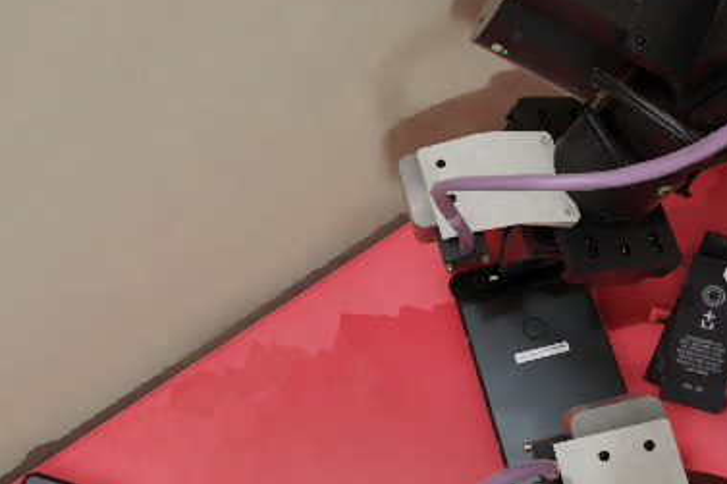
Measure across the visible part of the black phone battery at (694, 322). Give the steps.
True span ≈ 8.9 cm
Endpoints: (677, 404), (708, 256)
Span in the image = sqrt((708 - 677)^2 + (404 - 256)^2) = 151 px
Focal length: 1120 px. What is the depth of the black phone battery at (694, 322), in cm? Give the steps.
Distance = focal length * true span / span in the image = 1120 * 8.9 / 151 = 66.0 cm
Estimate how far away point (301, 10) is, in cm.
49.4
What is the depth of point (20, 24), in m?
0.41
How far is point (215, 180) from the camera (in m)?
0.57
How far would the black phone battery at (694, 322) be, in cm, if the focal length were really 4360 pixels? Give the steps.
Distance = focal length * true span / span in the image = 4360 * 8.9 / 151 = 257.0 cm
